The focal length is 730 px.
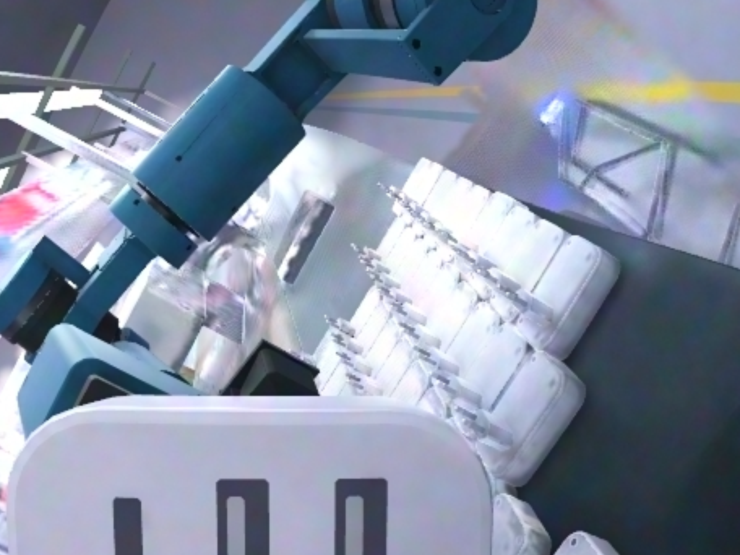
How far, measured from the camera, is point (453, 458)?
0.083 metres

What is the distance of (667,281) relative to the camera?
1.440 feet

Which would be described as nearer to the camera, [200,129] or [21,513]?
[21,513]

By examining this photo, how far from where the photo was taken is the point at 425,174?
0.934 meters

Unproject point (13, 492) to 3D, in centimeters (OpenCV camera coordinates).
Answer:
(-4.2, 2.6, 7.7)

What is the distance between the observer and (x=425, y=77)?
1.177ft

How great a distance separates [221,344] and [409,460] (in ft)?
6.352

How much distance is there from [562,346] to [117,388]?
34.6cm

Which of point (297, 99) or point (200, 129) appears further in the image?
point (297, 99)

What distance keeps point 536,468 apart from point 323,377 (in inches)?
18.78

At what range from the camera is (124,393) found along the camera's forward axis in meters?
0.227

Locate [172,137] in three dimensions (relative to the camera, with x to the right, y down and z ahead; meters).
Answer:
(-0.118, -0.085, 0.425)

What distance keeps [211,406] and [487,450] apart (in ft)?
1.438

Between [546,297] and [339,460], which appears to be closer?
[339,460]

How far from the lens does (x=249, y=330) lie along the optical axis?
5.554ft

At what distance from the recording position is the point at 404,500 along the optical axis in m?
0.082

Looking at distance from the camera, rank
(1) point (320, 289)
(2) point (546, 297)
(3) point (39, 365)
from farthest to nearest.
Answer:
1. (1) point (320, 289)
2. (2) point (546, 297)
3. (3) point (39, 365)

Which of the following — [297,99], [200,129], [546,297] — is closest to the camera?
[200,129]

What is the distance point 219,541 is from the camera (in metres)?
0.079

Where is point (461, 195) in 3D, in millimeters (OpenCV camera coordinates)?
(99, -88, 782)

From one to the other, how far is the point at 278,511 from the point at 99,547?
0.071 ft

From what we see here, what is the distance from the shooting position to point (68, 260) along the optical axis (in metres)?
0.426

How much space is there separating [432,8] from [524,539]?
0.298m
